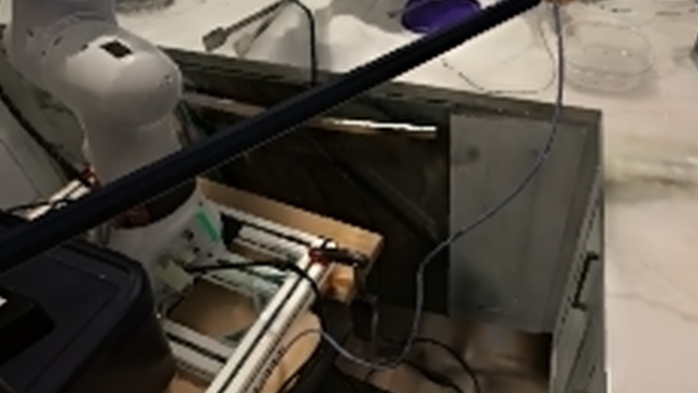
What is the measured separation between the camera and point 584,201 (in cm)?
101.7

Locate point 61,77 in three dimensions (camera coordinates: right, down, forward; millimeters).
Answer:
(-306, -142, 659)

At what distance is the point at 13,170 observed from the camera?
151.9 centimetres

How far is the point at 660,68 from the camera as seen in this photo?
86.8cm

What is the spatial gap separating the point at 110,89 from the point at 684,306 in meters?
0.69

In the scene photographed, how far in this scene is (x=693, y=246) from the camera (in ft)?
2.04

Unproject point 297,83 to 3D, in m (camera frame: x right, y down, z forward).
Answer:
(-0.085, -0.226, 1.045)

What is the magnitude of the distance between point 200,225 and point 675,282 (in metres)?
0.68

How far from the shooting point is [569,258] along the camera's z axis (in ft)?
3.82

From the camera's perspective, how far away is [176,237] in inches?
34.15

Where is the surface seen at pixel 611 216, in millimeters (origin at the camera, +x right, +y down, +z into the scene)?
(361, 26, 673)

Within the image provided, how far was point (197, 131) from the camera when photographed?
1.26 meters

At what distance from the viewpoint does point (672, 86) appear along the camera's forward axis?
32.70 inches

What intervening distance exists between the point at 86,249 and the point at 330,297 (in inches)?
13.15

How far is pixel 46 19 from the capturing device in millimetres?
672
